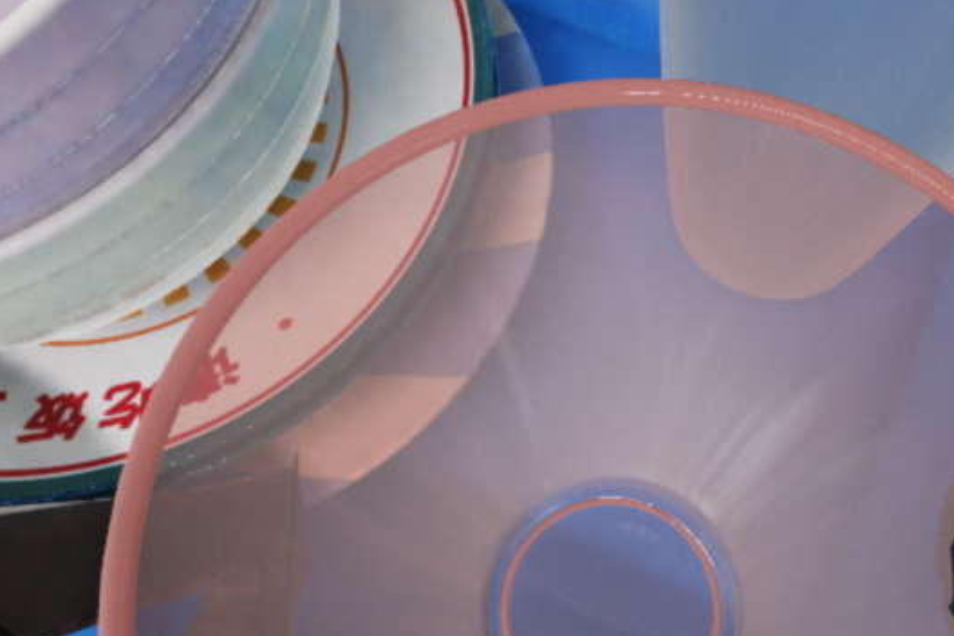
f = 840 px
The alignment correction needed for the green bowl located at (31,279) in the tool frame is 0.099 m left and 0.024 m up.
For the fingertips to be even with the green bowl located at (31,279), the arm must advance 0.044 m.
